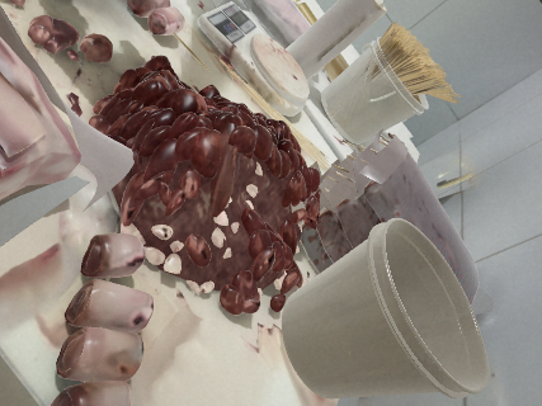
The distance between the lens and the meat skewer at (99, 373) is 10.9 inches.
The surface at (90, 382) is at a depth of 10.7 inches.
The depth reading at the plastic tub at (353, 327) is 15.3 inches.
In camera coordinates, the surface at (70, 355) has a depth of 10.9 inches.
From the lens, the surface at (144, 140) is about 15.0 inches away.
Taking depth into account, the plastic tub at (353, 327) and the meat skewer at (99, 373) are 8.8 inches apart.
